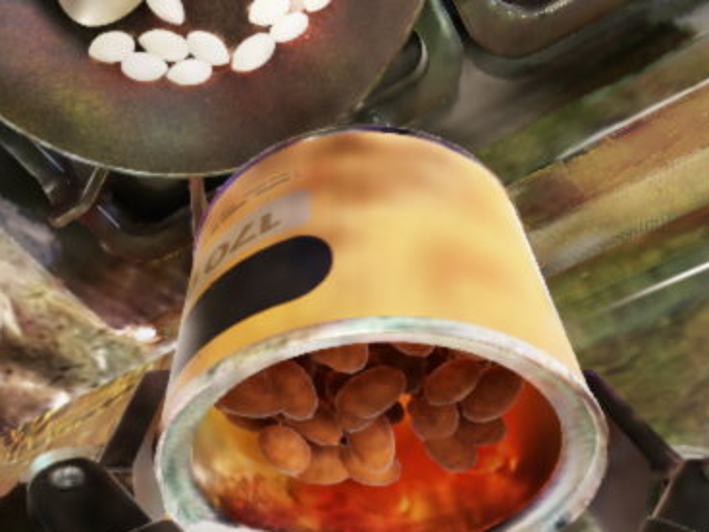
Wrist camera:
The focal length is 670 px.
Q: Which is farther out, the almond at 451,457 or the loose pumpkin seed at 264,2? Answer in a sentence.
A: Depth comparison of the almond at 451,457 and the loose pumpkin seed at 264,2: the farther is the loose pumpkin seed.
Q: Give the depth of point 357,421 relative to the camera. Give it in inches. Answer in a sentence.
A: From the viewpoint of this photo, point 357,421 is 5.6 in away.
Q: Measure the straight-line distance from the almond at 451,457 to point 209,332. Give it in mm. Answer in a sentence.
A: The distance from the almond at 451,457 to point 209,332 is 68 mm.
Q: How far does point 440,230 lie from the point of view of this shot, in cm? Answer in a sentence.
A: Along the camera's viewing axis, point 440,230 is 12.2 cm out.
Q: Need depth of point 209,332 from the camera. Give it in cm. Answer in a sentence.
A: The estimated depth of point 209,332 from the camera is 11.5 cm.
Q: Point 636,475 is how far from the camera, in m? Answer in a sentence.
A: The z-distance from the camera to point 636,475 is 0.115 m.
